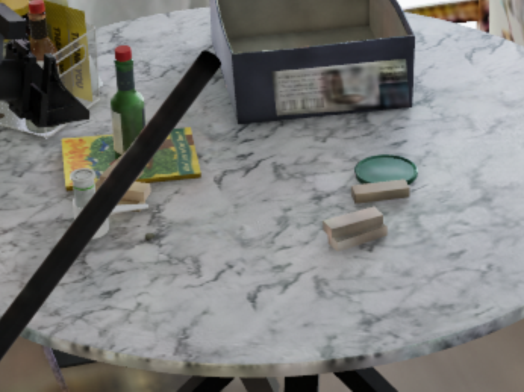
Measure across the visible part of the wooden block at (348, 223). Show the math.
True size ≈ 7.7 cm
Edge pixels: (324, 230), (381, 214)
Size in pixels = √((381 - 324)² + (230 - 214)²) = 59 px
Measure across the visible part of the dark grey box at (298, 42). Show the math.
True size ≈ 32.2 cm
Edge pixels: (215, 51), (413, 31)
Size in pixels = √((413 - 215)² + (51 - 31)²) = 199 px
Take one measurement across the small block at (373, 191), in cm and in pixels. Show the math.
True size ≈ 8.0 cm
Edge pixels: (351, 194), (410, 187)
Size in pixels = √((410 - 351)² + (194 - 187)²) = 59 px
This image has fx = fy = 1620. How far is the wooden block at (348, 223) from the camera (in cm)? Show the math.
Distance from the camera = focal length × true size / size in pixels = 1620 × 7.7 / 59 = 211.4 cm
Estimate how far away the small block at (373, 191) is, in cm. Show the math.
Distance from the camera = focal length × true size / size in pixels = 1620 × 8.0 / 59 = 219.7 cm
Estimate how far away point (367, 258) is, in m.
2.070
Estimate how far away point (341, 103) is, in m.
2.408
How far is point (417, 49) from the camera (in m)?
2.591
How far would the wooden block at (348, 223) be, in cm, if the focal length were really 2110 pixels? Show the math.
Distance from the camera = focal length × true size / size in pixels = 2110 × 7.7 / 59 = 275.4 cm
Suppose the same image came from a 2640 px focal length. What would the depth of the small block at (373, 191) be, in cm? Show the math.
Distance from the camera = focal length × true size / size in pixels = 2640 × 8.0 / 59 = 358.0 cm
